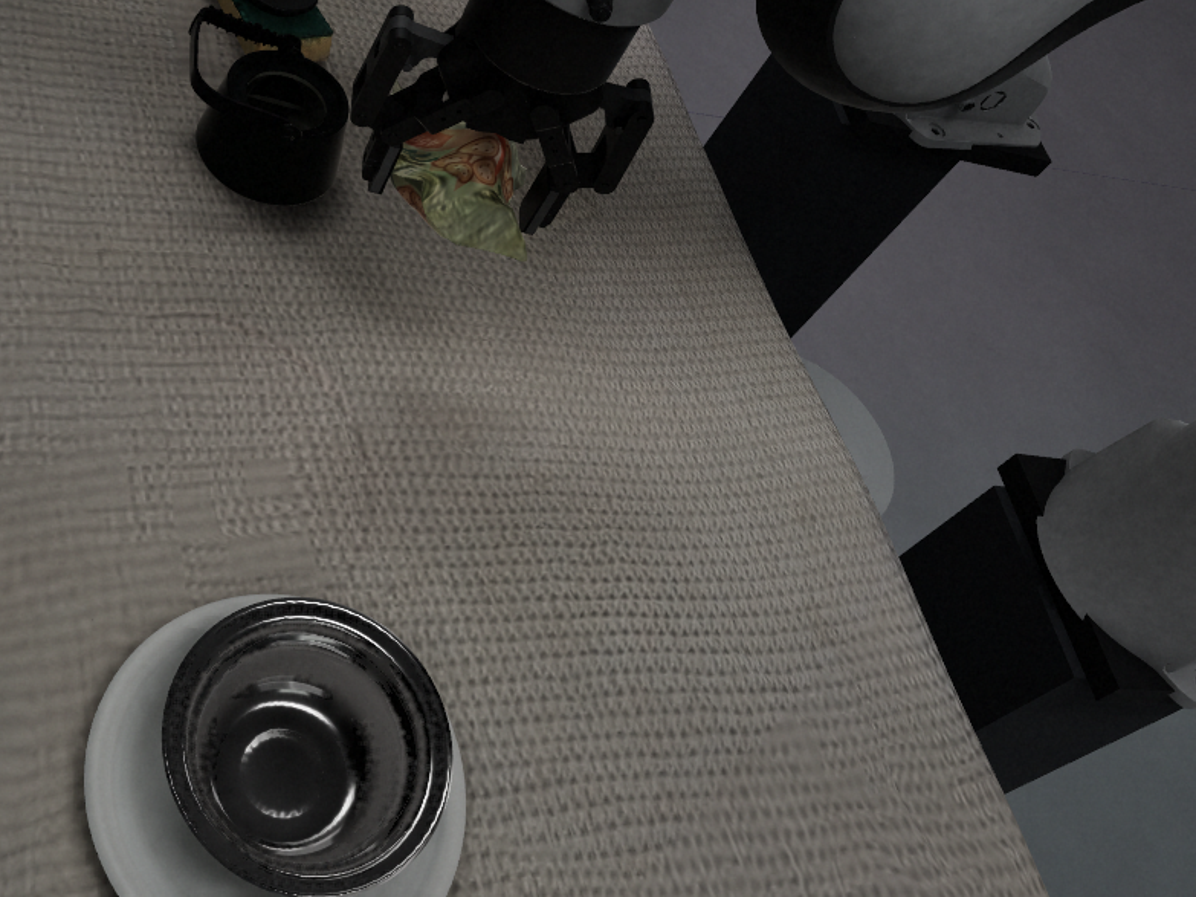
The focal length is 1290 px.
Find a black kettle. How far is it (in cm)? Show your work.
Pixel: (268, 142)
Edges: (230, 190), (288, 33)
Size in the image = √((288 - 230)² + (190 - 33)²) = 167 px
True size ≈ 10.7 cm
Distance from the camera = focal length × true size / size in the image = 1290 × 10.7 / 167 = 82.7 cm
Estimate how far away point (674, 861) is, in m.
0.645
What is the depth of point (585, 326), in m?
0.855
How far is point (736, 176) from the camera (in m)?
1.265
